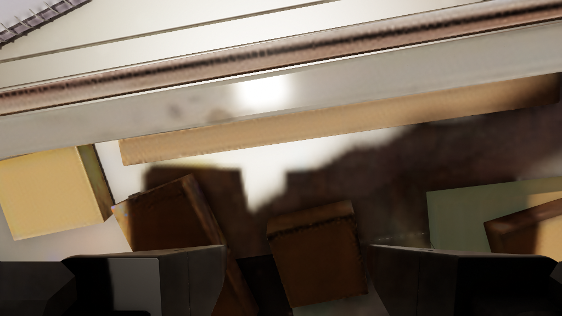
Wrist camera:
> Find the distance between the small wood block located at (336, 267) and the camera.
around 20 cm
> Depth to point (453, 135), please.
around 20 cm
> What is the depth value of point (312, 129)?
around 18 cm
